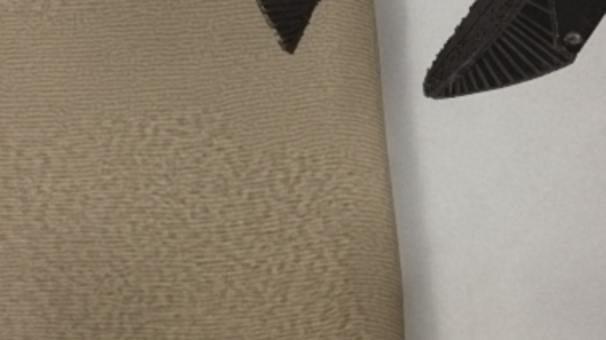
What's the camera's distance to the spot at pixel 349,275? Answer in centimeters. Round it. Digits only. 107
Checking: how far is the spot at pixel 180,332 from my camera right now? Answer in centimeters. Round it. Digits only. 107
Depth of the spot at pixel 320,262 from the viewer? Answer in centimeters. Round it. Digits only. 108
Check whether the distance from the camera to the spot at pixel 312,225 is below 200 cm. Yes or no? Yes.
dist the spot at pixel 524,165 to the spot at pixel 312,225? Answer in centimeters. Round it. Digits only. 8
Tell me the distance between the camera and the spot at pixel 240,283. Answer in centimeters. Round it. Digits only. 108
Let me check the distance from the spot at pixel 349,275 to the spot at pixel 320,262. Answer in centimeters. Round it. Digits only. 1
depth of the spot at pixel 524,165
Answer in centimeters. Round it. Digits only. 112
